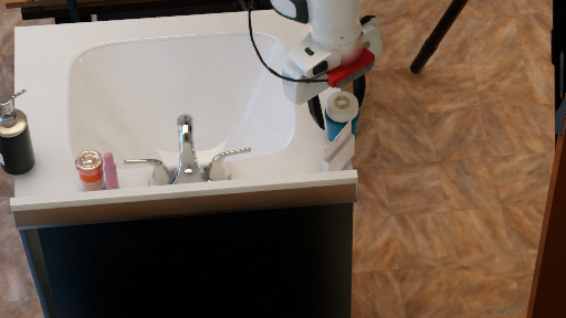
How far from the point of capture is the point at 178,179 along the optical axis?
3.04 m

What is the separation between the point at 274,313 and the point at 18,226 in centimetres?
57.7

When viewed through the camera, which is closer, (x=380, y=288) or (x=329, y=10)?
(x=329, y=10)

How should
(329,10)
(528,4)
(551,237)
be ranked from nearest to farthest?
1. (329,10)
2. (551,237)
3. (528,4)

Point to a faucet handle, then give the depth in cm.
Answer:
[161,171], 302.4 cm

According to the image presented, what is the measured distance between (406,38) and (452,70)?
158 mm

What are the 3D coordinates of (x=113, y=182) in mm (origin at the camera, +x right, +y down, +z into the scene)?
(-302, 42, 3023)

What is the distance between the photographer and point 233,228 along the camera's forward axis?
3091 millimetres

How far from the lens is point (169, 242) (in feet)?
10.20

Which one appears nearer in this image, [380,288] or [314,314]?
[314,314]

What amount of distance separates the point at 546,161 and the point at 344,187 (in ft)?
4.09

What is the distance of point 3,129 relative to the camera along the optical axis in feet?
9.84

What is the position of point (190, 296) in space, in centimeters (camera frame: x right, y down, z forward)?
(-17.7, 26.3, 325.7)

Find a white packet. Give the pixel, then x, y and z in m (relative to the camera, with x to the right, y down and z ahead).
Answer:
(339, 151), at (0.102, -0.013, 3.034)

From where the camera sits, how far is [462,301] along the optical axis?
3.90 m

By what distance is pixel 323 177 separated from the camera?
2997 millimetres

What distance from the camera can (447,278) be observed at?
393.7 cm

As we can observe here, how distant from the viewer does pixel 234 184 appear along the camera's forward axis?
2.99 meters

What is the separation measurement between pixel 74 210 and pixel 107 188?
7.9 cm
